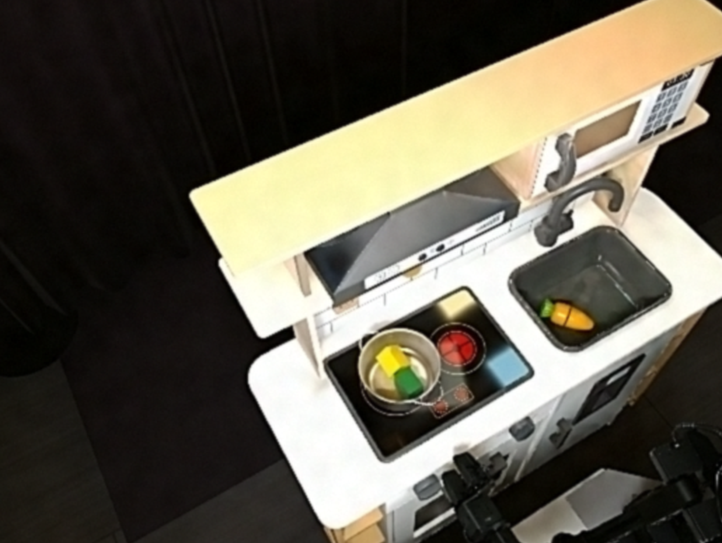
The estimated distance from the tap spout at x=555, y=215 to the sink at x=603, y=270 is 18 centimetres.
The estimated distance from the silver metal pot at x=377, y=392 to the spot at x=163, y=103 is 87 centimetres.
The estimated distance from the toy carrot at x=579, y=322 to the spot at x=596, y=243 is 17 centimetres.
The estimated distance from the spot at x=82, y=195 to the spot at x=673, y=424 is 146 centimetres.
